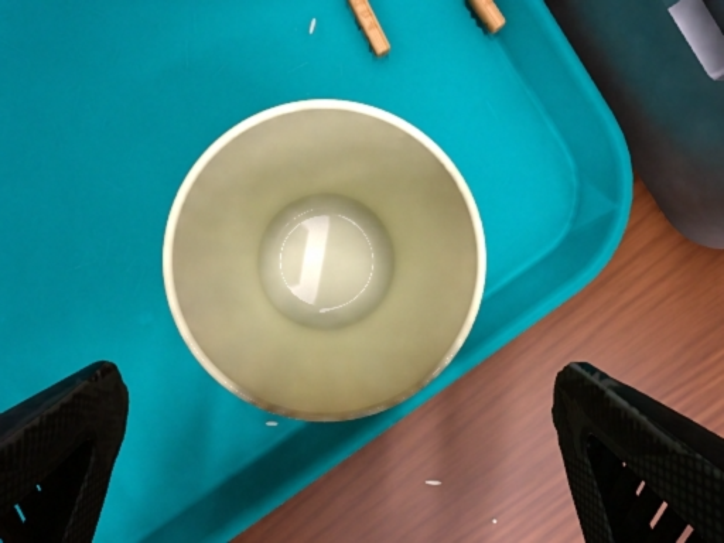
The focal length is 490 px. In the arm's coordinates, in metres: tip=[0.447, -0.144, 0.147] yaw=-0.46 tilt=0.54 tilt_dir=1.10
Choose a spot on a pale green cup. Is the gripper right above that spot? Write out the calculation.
Pale green cup: pixel (334, 316)
Going straight down, the gripper lands at: (331, 324)
Error right in the picture ≈ 0.002 m
Error up in the picture ≈ 0.003 m
Picture right, in the arm's axes = (cos(yaw), sin(yaw)) = (cos(-0.46), sin(-0.46)) = (0.896, -0.444)
Picture up, in the arm's axes = (-sin(yaw), cos(yaw)) = (0.444, 0.896)
Move = error right × picture right + error up × picture up = 0.002 × (0.896, -0.444) + 0.003 × (0.444, 0.896) = (0.003, 0.002) m
New position = tip + move = (0.447, -0.144) + (0.003, 0.002) = (0.450, -0.142) m
Length of the move = √(0.003² + 0.002²) = 0.004 m
Lined up (within 0.02 m)? 0.004 < 0.02, so yes
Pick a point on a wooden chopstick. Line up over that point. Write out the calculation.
Wooden chopstick: pixel (489, 21)
Going straight down, the gripper lands at: (331, 324)
Error right in the picture ≈ 0.061 m
Error up in the picture ≈ 0.122 m
Picture right, in the arm's axes = (cos(yaw), sin(yaw)) = (cos(-0.46), sin(-0.46)) = (0.896, -0.444)
Picture up, in the arm's axes = (-sin(yaw), cos(yaw)) = (0.444, 0.896)
Move = error right × picture right + error up × picture up = 0.061 × (0.896, -0.444) + 0.122 × (0.444, 0.896) = (0.109, 0.082) m
New position = tip + move = (0.447, -0.144) + (0.109, 0.082) = (0.556, -0.062) m
Length of the move = √(0.109² + 0.082²) = 0.136 m
Lined up before the move (within 0.02 m)? 0.136 ≥ 0.02, so no
